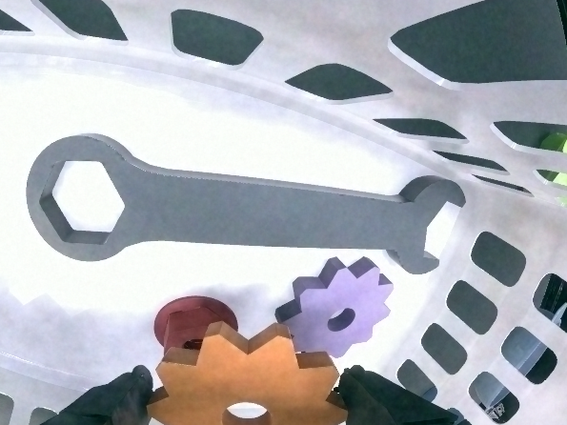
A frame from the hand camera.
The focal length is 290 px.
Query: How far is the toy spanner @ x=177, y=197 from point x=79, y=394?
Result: 117 mm
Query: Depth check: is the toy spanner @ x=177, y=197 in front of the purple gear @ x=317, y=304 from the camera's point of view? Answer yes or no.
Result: yes
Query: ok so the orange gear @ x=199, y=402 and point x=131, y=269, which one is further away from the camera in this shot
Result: point x=131, y=269
